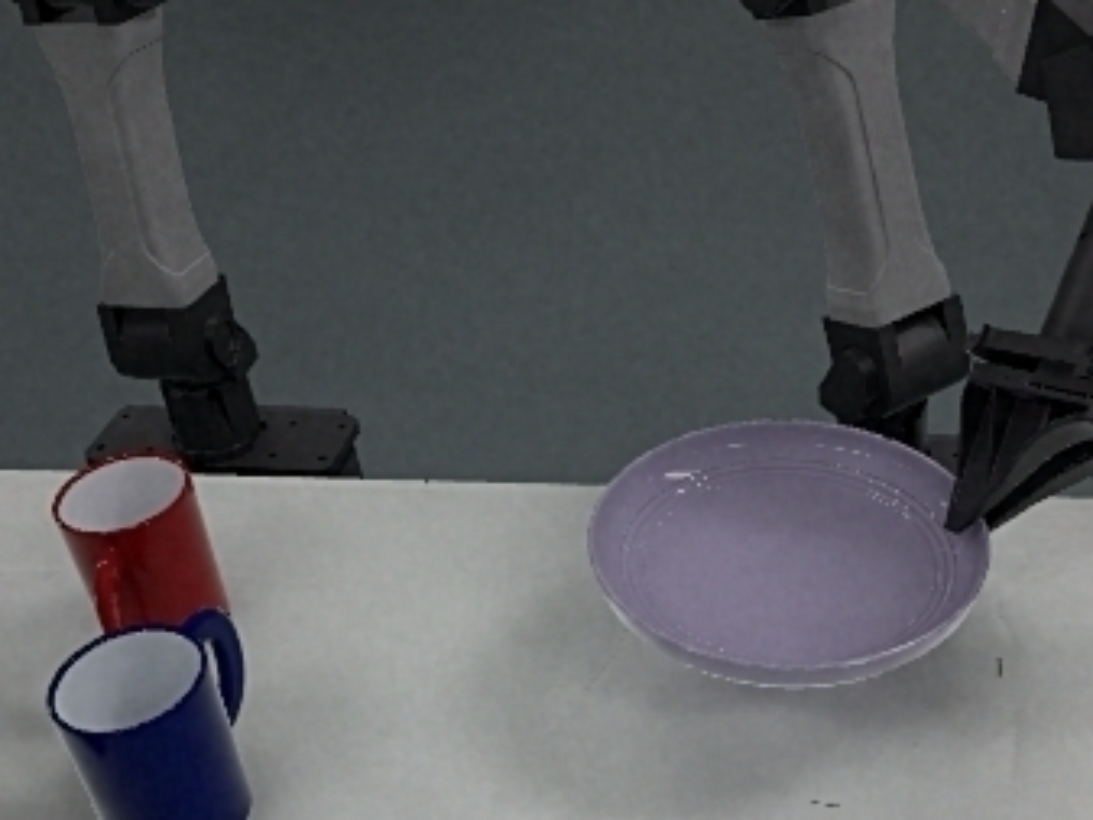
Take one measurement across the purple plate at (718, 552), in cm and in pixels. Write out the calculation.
Real size ≈ 19.9 cm
Edges: (590, 552), (989, 552)
Size in pixels = 989 - 590 = 399 px
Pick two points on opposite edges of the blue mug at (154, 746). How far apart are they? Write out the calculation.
Real size ≈ 7.0 cm
Edges: (75, 766), (232, 728)
Size in pixels = √((232 - 75)² + (766 - 728)²) = 162 px
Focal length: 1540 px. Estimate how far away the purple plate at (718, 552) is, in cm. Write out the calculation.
Depth = focal length × real size / size in pixels = 1540 × 19.9 / 399 = 76.8 cm
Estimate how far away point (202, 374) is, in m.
1.074
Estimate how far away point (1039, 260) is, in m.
2.657
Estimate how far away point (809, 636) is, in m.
0.737
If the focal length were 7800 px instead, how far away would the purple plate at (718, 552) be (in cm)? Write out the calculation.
Depth = focal length × real size / size in pixels = 7800 × 19.9 / 399 = 389.0 cm
